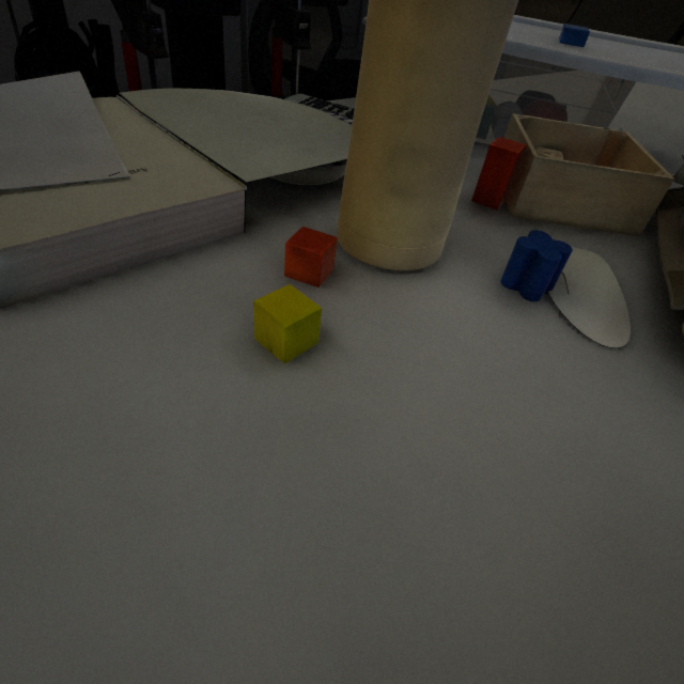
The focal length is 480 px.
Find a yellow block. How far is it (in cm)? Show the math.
Location: (275, 316)
Edge pixels: (269, 293), (305, 350)
Apparent size = √((305 - 269)² + (350 - 293)²) = 67 px
True size ≈ 4.2 cm
Depth = focal length · true size / apparent size = 480 · 4.2 / 67 = 30.1 cm
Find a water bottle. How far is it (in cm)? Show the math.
Location: (435, 120)
Edge pixels: (352, 120), (475, 138)
Apparent size = √((475 - 352)² + (138 - 120)²) = 124 px
True size ≈ 8.6 cm
Depth = focal length · true size / apparent size = 480 · 8.6 / 124 = 33.3 cm
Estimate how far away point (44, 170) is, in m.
0.352
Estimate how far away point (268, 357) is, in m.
0.300
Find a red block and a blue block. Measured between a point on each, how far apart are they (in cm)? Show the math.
Red block: pixel (316, 250), depth ≈ 34.1 cm
Blue block: pixel (525, 265), depth ≈ 36.9 cm
Difference across the image ≈ 16.0 cm
Depth difference = 36.9 - 34.1 = 2.8 cm
Distance = √(difference across the image² + depth difference²) = √(16.0² + 2.8²) = 16.2 cm
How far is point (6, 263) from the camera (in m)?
0.291
